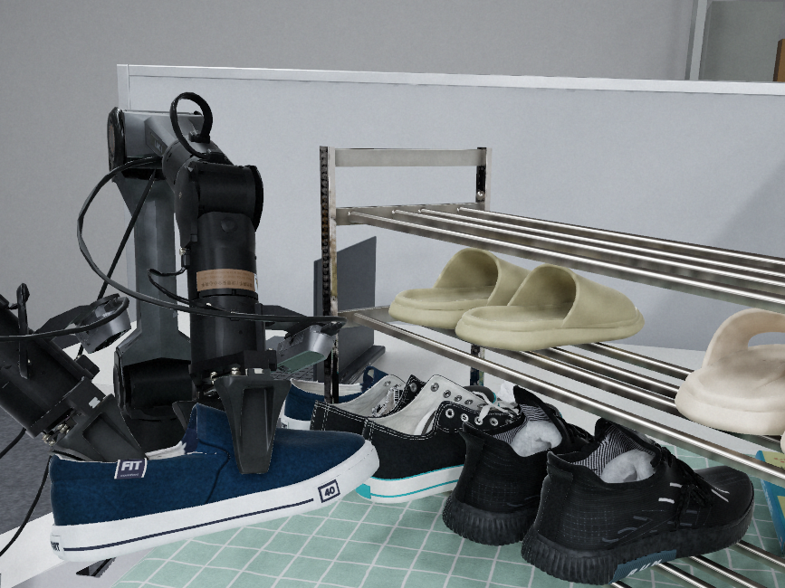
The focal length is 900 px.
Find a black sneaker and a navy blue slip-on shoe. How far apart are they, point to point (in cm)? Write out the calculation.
Black sneaker: at (571, 510), depth ≈ 73.2 cm
Navy blue slip-on shoe: at (309, 461), depth ≈ 71.1 cm
Difference across the image ≈ 21.4 cm
Depth difference = 73.2 - 71.1 = 2.1 cm
Total distance = √(difference across the image² + depth difference²) = √(21.4² + 2.1²) = 21.5 cm
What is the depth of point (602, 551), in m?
0.725
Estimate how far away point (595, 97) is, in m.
1.822
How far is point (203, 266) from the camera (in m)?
0.723
